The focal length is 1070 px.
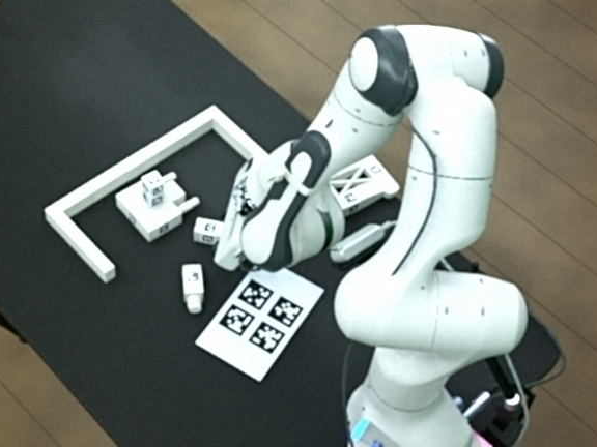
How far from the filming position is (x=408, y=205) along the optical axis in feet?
4.54

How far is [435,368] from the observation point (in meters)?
1.47

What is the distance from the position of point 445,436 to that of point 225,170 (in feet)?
2.25

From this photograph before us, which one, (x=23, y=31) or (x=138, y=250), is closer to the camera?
(x=138, y=250)

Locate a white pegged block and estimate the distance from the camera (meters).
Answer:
[164, 216], 1.901 meters

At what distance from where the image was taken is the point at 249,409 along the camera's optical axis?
173.7 centimetres

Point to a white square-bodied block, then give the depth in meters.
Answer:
(195, 277), 1.835 meters

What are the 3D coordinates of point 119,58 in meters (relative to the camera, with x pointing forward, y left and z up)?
(2.153, 0.359, 0.332)

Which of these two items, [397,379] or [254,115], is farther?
[254,115]

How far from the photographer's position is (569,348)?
8.917ft

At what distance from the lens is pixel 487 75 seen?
1.42 m

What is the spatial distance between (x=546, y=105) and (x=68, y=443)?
1.70 meters

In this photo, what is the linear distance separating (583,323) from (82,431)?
128.6cm

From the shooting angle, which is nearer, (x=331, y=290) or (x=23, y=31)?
(x=331, y=290)

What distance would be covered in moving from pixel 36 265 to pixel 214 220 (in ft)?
1.06

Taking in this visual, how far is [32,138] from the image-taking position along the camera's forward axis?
6.614ft

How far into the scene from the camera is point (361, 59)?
137.5 cm

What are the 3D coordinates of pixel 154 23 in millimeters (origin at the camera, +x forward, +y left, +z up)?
(2219, 297, 415)

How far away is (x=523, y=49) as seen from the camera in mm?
3326
